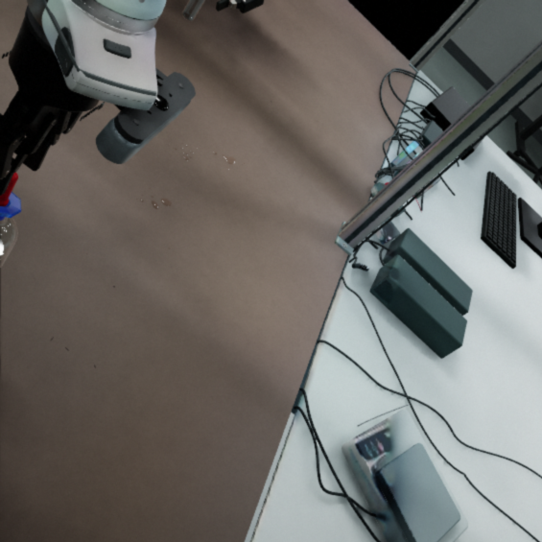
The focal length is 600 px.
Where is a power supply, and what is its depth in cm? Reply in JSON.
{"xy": [400, 294], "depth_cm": 112.1}
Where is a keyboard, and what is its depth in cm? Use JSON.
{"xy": [505, 214], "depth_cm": 178.8}
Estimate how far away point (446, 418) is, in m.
1.08
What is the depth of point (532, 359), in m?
1.43
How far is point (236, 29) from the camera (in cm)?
137.9
